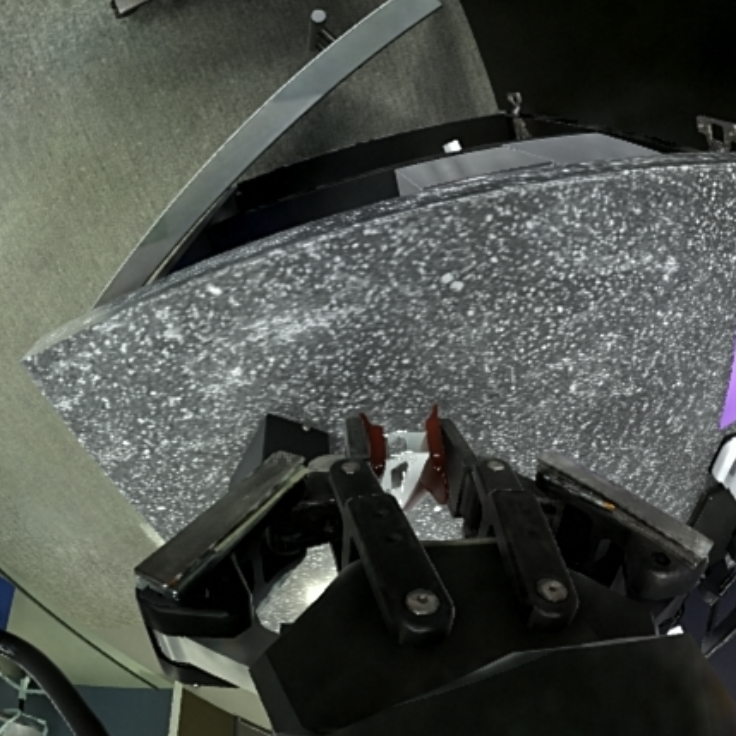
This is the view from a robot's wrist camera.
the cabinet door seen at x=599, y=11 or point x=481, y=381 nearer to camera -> point x=481, y=381
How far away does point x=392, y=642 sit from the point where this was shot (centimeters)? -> 6.7 centimeters
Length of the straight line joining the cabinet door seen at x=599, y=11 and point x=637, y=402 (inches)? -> 18.7 inches
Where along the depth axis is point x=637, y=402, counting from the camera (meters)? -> 0.297 meters
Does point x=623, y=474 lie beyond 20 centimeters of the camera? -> yes
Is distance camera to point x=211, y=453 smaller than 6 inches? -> no
